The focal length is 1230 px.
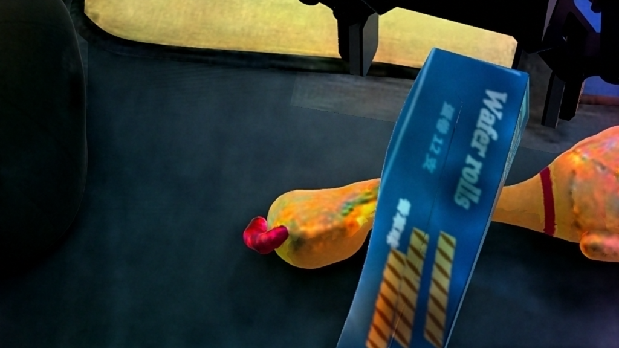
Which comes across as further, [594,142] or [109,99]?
[109,99]

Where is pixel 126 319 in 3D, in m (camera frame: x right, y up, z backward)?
(-0.099, -0.078, -0.665)

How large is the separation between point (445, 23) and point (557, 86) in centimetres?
21.8

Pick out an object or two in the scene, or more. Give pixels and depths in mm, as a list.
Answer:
- blue cookie box (461,142): 602 mm

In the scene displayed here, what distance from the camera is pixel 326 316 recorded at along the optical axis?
0.653m

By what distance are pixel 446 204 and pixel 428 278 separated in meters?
0.037

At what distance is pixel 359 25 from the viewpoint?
1.806 feet

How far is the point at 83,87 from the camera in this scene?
0.691 m

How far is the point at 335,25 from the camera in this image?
749 millimetres

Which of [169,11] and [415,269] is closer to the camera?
[415,269]

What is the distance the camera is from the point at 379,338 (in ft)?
1.900

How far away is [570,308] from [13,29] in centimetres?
33.0

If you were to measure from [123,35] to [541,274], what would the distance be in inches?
11.71

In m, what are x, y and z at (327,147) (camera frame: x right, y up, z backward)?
(0.010, 0.015, -0.709)

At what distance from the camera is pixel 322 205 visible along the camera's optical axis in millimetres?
639

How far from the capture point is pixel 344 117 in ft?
2.357

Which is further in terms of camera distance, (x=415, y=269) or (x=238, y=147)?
(x=238, y=147)

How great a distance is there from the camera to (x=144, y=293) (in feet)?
2.203
